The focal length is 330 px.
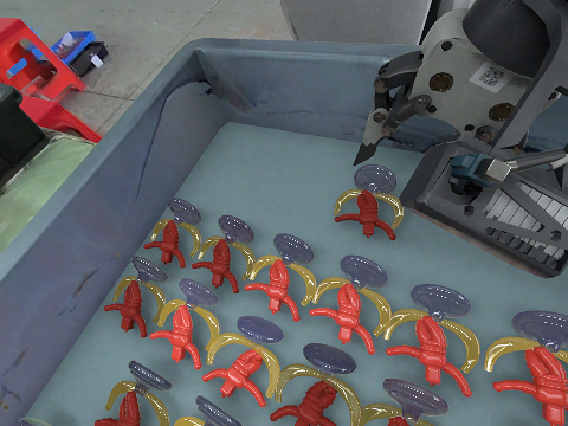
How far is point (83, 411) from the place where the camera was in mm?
253

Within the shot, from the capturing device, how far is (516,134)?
0.460 ft

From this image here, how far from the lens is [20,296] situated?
9.18 inches

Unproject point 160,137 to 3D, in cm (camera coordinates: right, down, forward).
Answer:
(-12.6, -7.7, 32.4)

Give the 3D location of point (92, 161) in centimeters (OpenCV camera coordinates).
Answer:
(-16.4, -4.4, 26.9)

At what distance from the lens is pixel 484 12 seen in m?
0.170

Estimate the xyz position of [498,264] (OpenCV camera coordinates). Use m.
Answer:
(0.166, 0.040, 0.267)

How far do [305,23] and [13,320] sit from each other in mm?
428

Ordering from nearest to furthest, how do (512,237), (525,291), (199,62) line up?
(512,237) → (525,291) → (199,62)

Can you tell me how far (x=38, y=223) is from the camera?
240 mm

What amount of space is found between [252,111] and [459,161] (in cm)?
29.3

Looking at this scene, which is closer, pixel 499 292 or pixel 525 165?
pixel 525 165

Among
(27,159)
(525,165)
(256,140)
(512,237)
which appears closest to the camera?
(525,165)

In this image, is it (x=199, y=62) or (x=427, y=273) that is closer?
(x=427, y=273)

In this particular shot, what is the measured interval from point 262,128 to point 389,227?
201mm

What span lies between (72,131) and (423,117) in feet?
4.331

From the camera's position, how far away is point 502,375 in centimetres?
22.7

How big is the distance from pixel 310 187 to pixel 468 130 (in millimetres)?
152

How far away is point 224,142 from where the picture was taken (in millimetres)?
396

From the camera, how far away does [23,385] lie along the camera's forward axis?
0.819 ft

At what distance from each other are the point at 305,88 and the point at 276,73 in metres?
0.033

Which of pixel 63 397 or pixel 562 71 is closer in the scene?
pixel 562 71

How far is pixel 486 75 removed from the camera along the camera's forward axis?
0.188m
